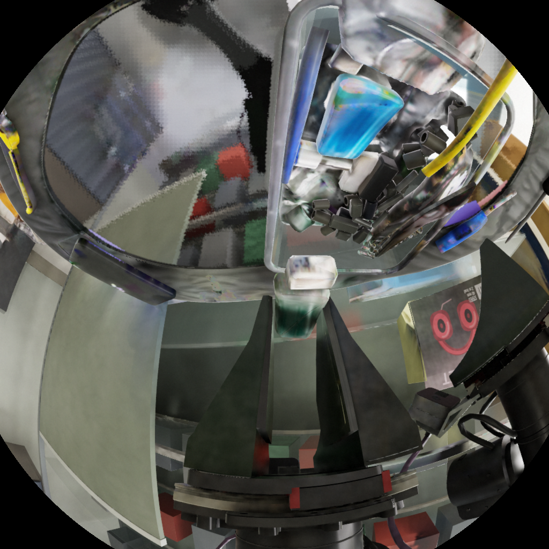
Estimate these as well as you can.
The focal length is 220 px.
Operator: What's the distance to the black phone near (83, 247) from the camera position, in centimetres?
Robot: 17.4
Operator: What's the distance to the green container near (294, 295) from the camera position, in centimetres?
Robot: 8.5
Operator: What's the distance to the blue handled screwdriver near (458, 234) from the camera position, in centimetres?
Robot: 17.2
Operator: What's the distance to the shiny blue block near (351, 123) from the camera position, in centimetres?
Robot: 8.0
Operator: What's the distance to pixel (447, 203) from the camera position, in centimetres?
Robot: 8.3
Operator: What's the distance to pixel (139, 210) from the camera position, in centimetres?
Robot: 15.8
